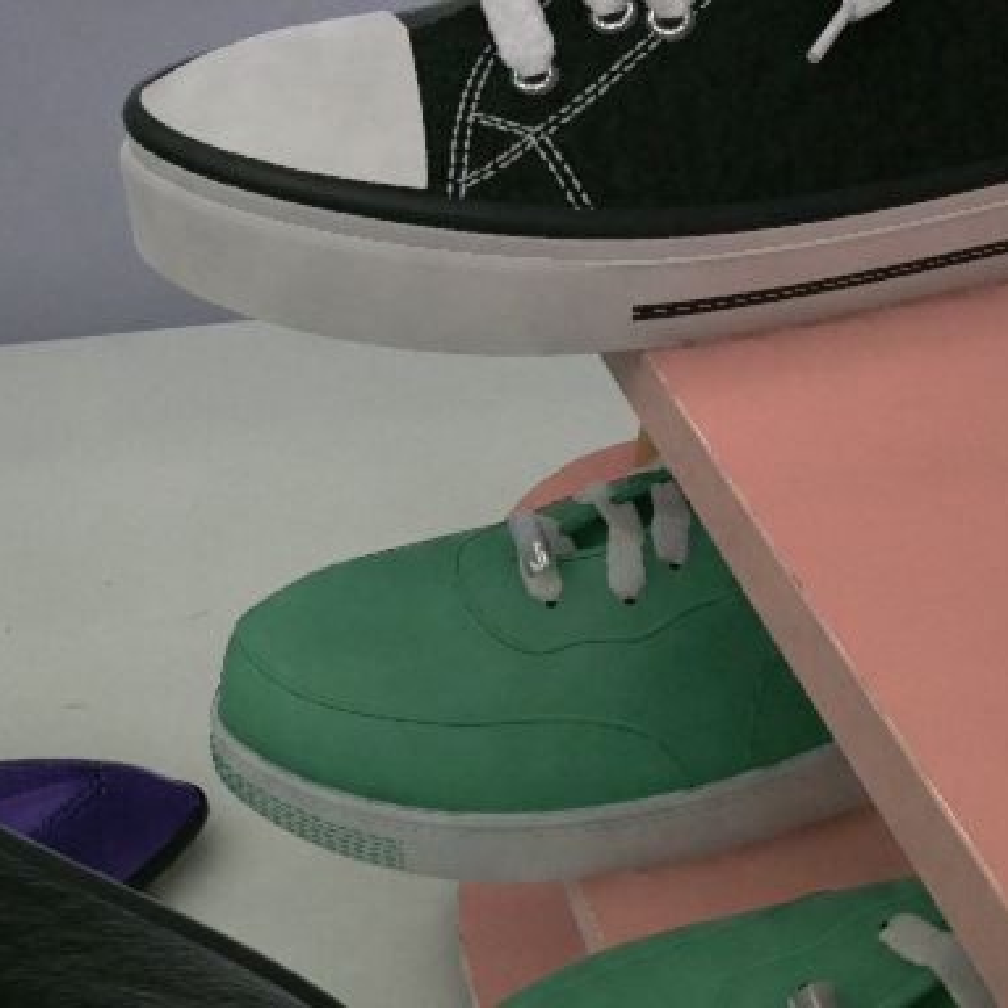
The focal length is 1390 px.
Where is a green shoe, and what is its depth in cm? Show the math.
Pixel: (402, 752)
Opposite edges: (468, 530), (571, 878)
Span in the image = sqrt((571 - 468)^2 + (878 - 530)^2) = 363 px
True span ≈ 9.5 cm
Distance = focal length * true span / span in the image = 1390 * 9.5 / 363 = 36.4 cm
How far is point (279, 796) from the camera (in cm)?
36.1
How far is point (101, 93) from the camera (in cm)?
83.2
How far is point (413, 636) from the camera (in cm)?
35.8
